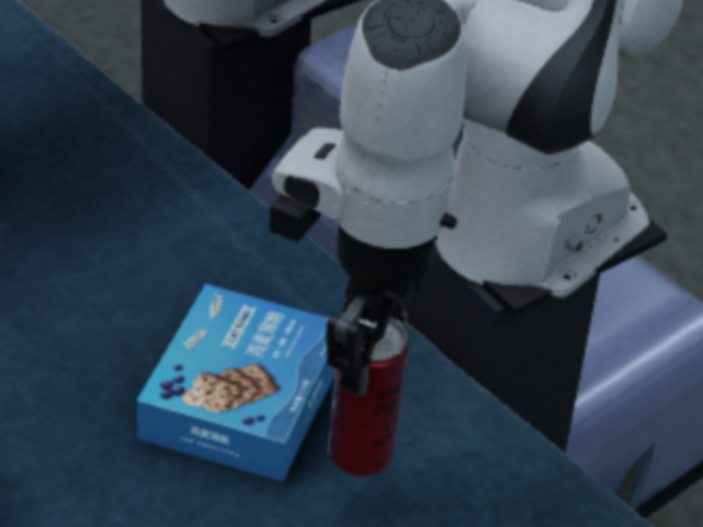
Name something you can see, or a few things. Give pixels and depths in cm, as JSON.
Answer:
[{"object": "blue cookie box", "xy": [251, 369], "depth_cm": 174.7}, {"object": "red soda can", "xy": [365, 418], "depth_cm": 160.0}]

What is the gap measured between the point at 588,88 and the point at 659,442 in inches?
41.55

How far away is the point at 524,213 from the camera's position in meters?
1.864

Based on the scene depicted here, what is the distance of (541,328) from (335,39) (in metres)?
0.417

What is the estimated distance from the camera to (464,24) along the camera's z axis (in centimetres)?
142.4

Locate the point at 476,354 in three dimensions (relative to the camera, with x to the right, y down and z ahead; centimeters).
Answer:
(12.5, 9.1, 195.7)

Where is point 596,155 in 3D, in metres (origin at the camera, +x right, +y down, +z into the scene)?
(0.243, -0.107, 1.934)

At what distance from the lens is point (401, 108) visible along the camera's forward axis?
135.9cm

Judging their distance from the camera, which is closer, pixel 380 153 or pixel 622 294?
pixel 380 153

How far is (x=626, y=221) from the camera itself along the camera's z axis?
1984 mm

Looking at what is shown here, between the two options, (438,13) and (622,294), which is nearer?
(438,13)

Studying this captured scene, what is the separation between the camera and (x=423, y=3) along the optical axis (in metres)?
1.371

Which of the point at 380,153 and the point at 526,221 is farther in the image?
the point at 526,221

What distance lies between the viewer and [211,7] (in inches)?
86.03

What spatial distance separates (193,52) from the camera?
7.259 ft

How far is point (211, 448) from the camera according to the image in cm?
172.2

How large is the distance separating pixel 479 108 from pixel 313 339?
410 millimetres

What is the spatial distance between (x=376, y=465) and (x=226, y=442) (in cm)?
14.5
